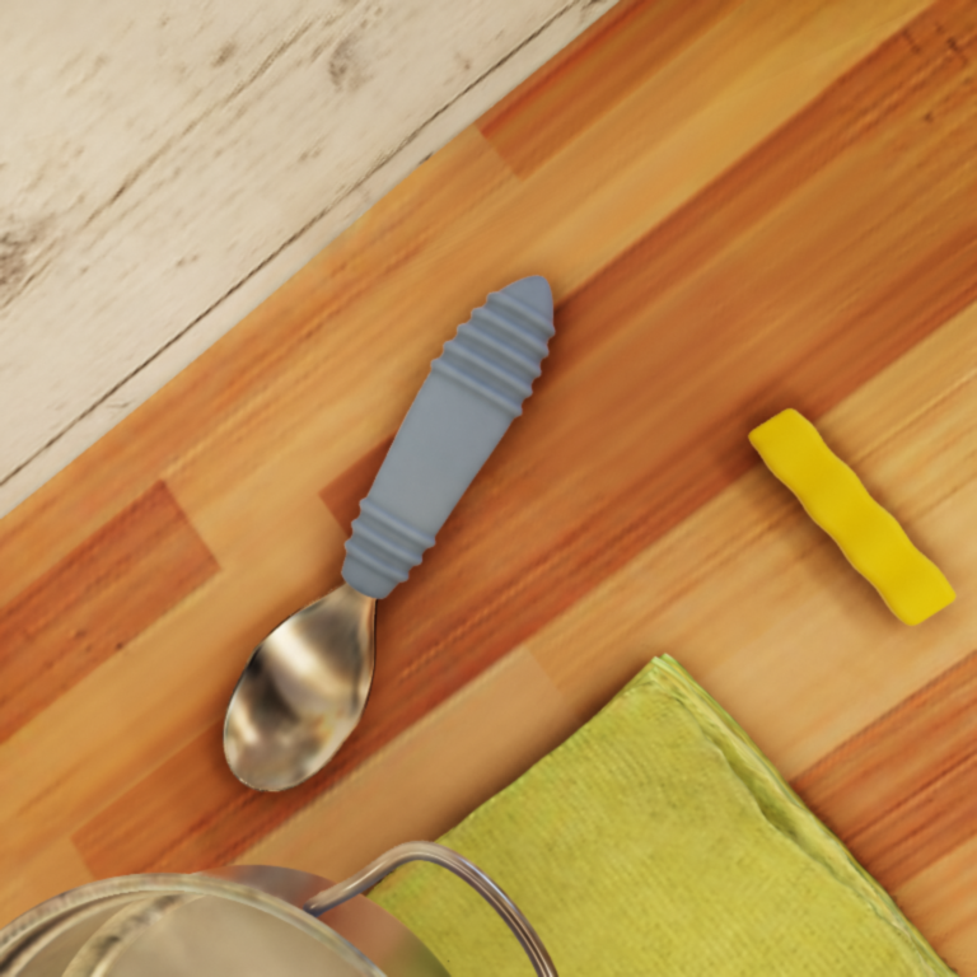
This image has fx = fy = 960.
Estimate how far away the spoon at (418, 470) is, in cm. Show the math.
True size ≈ 13.2 cm
Opposite edges: (252, 788), (519, 279)
Size in the image = √((519 - 252)² + (788 - 279)²) = 575 px
Distance = focal length · true size / size in the image = 960 · 13.2 / 575 = 22.0 cm
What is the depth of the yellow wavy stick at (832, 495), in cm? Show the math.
True size ≈ 5.2 cm
Opposite edges: (767, 421), (935, 613)
Size in the image = √((935 - 767)² + (613 - 421)²) = 255 px
Distance = focal length · true size / size in the image = 960 · 5.2 / 255 = 19.6 cm
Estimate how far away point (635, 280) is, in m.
0.224
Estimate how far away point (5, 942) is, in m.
0.144
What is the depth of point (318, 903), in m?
0.136
